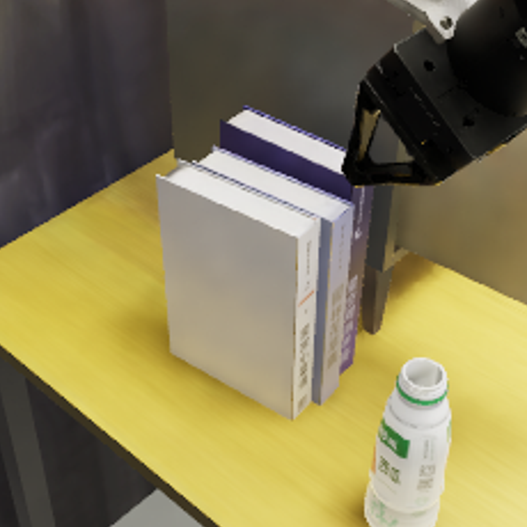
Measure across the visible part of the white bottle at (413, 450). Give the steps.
Real size ≈ 6.0 cm
Endpoints: (375, 444), (446, 456)
Apparent size = √((446 − 375)² + (456 − 444)²) = 72 px
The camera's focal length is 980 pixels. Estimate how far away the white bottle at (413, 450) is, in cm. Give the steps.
Depth = focal length × real size / apparent size = 980 × 6.0 / 72 = 81.7 cm
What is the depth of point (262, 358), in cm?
99.7
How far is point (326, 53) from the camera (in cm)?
93.0
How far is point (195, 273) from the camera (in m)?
0.993
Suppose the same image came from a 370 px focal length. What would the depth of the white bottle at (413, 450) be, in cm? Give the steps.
Depth = focal length × real size / apparent size = 370 × 6.0 / 72 = 30.8 cm
